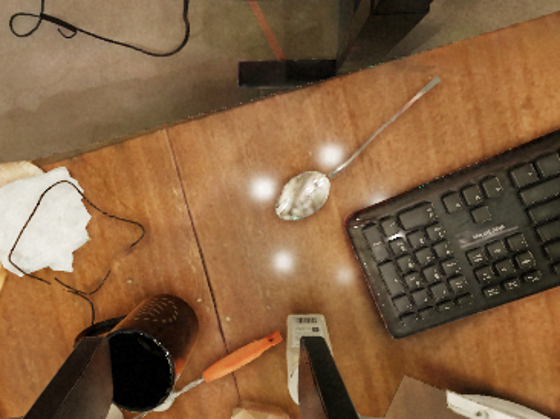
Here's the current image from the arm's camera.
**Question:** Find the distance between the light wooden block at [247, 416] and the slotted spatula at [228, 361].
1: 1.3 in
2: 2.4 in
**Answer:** 2: 2.4 in

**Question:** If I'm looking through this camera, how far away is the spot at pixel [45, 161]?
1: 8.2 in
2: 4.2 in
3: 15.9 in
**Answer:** 3: 15.9 in

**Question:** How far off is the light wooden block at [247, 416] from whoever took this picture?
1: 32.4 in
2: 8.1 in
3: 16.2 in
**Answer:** 3: 16.2 in

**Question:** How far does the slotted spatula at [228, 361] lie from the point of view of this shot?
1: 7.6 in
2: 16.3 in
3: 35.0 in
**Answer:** 2: 16.3 in

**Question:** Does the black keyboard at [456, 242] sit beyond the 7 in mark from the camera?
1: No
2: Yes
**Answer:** 2: Yes

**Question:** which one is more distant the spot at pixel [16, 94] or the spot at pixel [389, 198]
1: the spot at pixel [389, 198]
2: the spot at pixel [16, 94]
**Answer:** 2: the spot at pixel [16, 94]

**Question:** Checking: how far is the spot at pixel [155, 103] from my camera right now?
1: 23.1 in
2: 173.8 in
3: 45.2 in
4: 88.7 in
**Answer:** 3: 45.2 in

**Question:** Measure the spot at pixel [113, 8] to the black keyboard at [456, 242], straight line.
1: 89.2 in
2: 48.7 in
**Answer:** 2: 48.7 in

